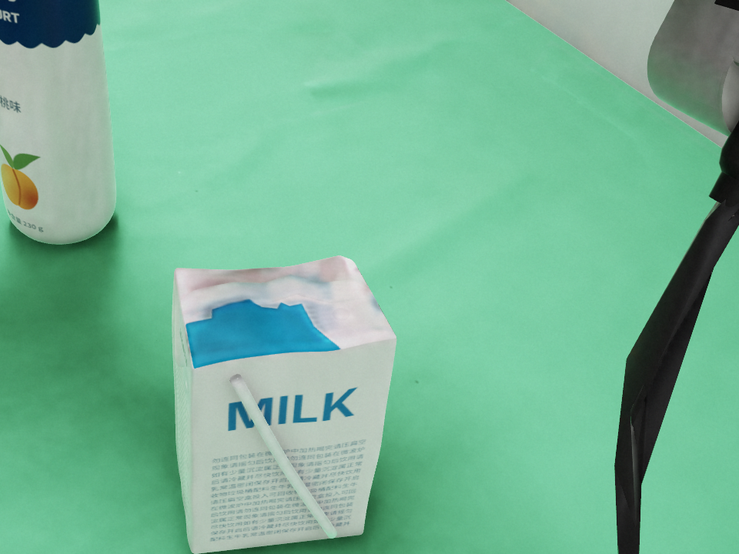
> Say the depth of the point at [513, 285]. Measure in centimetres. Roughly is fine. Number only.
47
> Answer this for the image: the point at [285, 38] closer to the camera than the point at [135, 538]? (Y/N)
N
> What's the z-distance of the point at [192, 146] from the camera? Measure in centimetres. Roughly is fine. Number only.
53
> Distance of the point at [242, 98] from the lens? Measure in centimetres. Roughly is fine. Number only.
57
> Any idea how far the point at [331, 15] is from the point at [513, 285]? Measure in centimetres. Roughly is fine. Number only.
27
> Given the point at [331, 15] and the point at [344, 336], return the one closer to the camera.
point at [344, 336]
